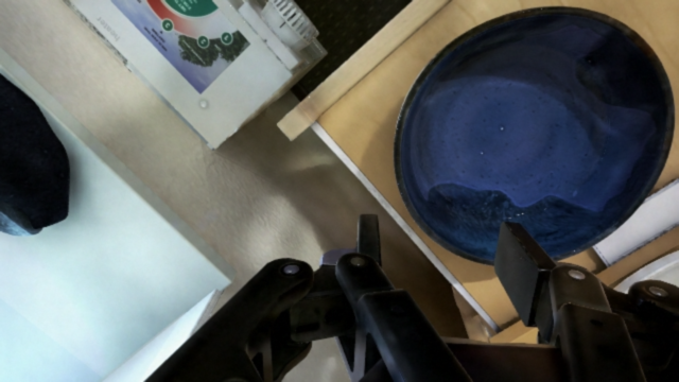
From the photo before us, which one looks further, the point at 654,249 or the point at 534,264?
the point at 654,249

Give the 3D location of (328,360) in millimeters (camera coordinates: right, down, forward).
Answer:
(-10, 156, 385)

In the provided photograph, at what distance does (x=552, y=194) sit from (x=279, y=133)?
0.442 meters

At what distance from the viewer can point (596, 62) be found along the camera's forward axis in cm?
29.8

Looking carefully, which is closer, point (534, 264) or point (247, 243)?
point (534, 264)

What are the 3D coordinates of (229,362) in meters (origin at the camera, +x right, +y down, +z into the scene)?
(-0.021, 0.033, 0.081)

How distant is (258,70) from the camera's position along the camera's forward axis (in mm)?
426

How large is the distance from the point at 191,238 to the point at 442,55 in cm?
22.2

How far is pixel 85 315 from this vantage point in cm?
34.2

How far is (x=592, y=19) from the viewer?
25.5cm

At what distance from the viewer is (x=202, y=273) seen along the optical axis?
12.62 inches

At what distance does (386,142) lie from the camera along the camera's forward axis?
35.7 centimetres

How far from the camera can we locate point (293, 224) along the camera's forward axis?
0.507 metres

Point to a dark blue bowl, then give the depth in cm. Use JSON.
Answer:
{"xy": [576, 109], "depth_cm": 32.6}

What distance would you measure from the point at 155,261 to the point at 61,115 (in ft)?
0.402

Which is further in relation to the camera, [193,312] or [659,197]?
[659,197]

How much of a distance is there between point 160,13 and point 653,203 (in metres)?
0.481

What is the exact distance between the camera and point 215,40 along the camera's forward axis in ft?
1.370
